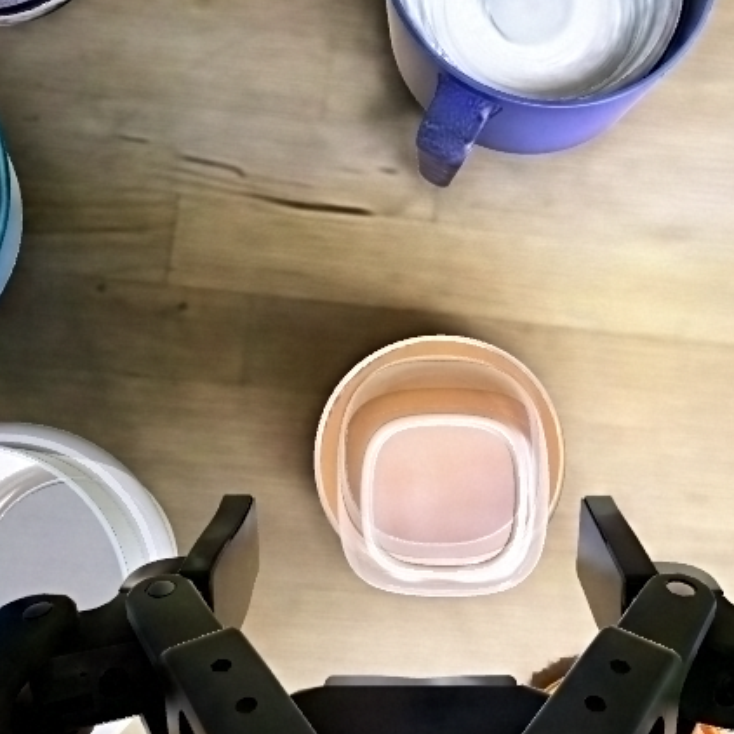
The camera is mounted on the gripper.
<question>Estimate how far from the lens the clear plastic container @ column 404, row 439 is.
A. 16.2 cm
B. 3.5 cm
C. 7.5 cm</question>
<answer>A.</answer>
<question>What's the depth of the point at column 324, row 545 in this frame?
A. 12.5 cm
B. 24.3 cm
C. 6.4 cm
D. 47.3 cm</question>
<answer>B.</answer>
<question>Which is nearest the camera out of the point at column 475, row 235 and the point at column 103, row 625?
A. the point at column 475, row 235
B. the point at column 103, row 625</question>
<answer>B.</answer>
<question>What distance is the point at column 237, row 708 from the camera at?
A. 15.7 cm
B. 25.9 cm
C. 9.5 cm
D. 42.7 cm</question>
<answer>C.</answer>
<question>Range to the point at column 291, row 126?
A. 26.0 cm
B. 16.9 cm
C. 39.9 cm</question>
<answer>A.</answer>
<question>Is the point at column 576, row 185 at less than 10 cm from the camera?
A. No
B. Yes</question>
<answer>A.</answer>
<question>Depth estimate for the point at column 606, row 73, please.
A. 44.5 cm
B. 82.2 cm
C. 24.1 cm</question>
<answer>C.</answer>
